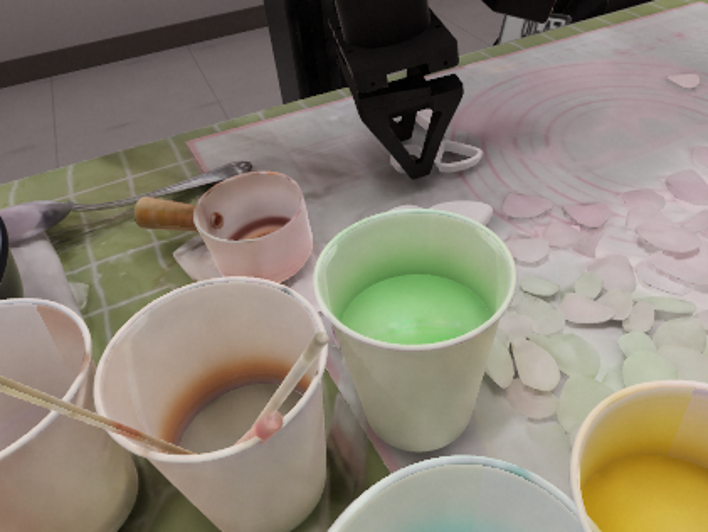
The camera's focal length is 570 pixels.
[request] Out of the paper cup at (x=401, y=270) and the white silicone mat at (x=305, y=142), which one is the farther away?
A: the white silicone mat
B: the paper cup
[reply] A
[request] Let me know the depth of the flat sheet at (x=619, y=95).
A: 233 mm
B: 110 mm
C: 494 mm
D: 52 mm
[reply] C
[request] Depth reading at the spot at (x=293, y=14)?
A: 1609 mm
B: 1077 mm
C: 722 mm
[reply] C
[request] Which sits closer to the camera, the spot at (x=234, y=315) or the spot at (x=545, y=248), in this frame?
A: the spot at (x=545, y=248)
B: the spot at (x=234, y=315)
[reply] B
